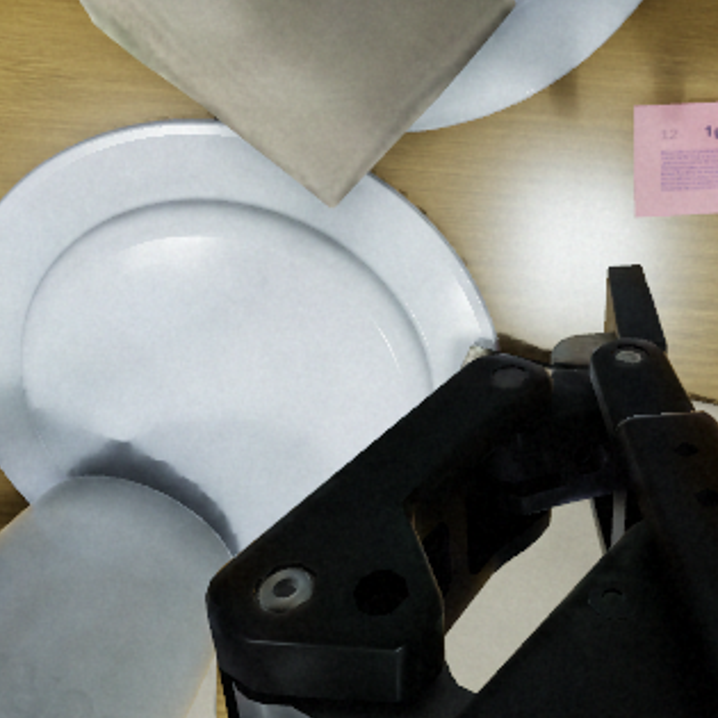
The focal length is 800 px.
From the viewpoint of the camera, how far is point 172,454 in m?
0.298

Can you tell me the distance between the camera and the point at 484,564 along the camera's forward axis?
11.6 cm

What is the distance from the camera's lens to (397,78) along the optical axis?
0.223 meters

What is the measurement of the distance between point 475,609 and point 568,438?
222 millimetres

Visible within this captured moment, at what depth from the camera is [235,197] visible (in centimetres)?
25.6

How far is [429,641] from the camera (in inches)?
3.17

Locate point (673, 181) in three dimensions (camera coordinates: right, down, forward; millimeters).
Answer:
(96, -54, 228)

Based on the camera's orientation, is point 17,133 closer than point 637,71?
No

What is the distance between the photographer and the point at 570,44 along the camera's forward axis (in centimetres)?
21.5

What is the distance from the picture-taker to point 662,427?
0.308 ft

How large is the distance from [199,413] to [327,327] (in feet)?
0.186

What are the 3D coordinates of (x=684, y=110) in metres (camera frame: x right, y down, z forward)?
(0.096, -0.074, 0.218)

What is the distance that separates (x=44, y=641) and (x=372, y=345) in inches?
4.77

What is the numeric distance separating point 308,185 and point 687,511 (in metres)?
0.182

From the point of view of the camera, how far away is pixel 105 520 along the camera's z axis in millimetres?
280

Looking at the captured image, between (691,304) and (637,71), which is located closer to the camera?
(637,71)

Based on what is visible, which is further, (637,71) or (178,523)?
(178,523)
